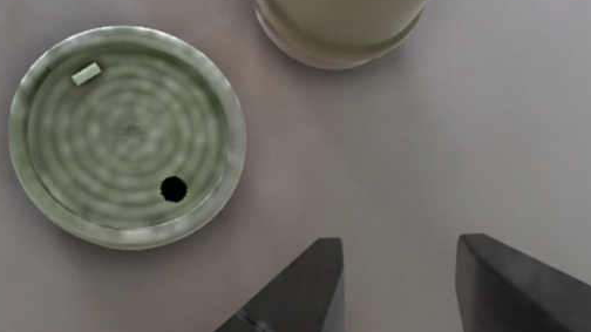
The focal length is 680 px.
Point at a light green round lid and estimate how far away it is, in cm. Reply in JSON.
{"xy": [121, 174], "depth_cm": 14.8}
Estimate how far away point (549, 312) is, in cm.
7.5
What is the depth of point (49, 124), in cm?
14.6
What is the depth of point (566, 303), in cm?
7.7
